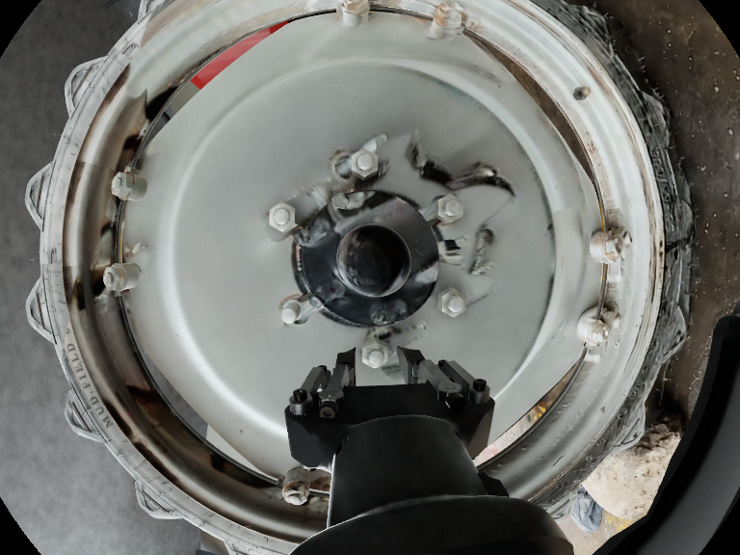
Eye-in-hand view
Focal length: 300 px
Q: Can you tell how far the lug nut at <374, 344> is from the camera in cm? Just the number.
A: 22.0
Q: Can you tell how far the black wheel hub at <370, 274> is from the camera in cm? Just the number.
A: 17.1
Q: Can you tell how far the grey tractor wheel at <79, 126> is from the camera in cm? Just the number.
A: 17.5
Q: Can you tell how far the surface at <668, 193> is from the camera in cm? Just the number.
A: 20.5
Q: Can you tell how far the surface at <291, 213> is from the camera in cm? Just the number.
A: 20.8
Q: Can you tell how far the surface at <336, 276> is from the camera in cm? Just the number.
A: 20.6
